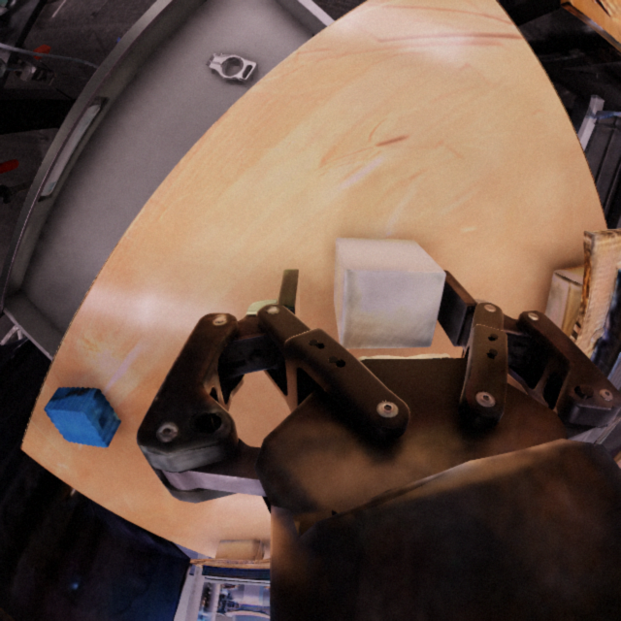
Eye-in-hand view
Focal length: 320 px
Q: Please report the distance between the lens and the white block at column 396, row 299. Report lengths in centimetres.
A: About 13.4 cm
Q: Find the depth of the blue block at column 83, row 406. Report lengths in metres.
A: About 0.212 m
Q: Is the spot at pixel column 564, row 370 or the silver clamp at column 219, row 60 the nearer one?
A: The spot at pixel column 564, row 370
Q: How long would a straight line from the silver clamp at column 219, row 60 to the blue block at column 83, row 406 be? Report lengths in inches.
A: About 14.5 in
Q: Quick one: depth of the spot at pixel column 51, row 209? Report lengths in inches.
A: About 13.7 in
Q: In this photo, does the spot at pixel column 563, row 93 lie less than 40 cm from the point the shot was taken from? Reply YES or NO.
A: NO
